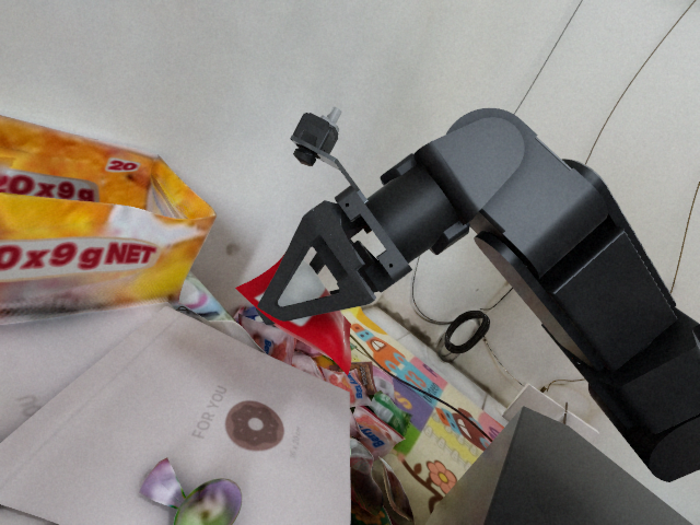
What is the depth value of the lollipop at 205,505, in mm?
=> Roughly 163 mm.
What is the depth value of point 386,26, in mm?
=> Roughly 487 mm.
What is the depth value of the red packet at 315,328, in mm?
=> Roughly 233 mm.
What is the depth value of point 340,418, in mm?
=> Roughly 291 mm.
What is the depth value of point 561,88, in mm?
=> Roughly 1016 mm.
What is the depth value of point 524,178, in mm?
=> Roughly 219 mm.
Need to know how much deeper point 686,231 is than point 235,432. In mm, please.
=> Roughly 654 mm.
